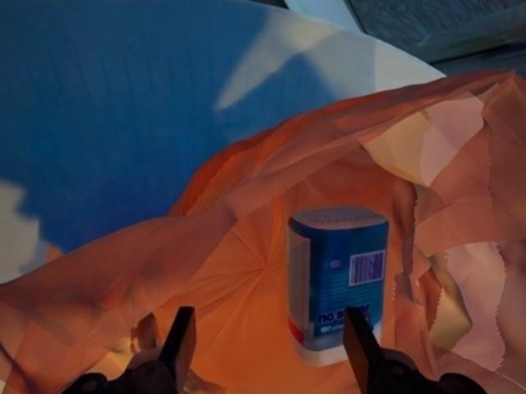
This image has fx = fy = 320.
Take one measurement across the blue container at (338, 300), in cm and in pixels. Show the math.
Physical span: about 9.6 cm
Edges: (338, 206), (338, 361)
Span in the image = 361 - 206 = 155 px
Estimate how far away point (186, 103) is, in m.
0.18
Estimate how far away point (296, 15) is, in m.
0.18
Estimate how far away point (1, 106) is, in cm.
15.1
